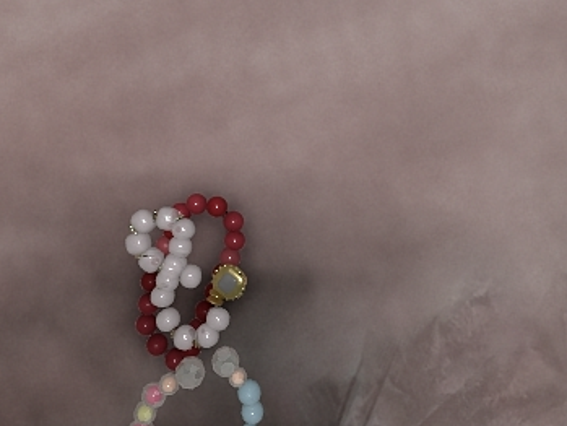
measured distance point (109,378) to the white bead bracelet located at (205,337): 58 mm.
the red bead bracelet located at (234,236) camera depth: 182 mm.
line length point (325,231) to the red bead bracelet located at (234,236): 45 mm.
range point (301,226) to point (51,332): 131 mm.
camera-to-white bead bracelet located at (205,337) distance: 174 mm.
distance between point (379,425) and point (62,225): 180 mm.
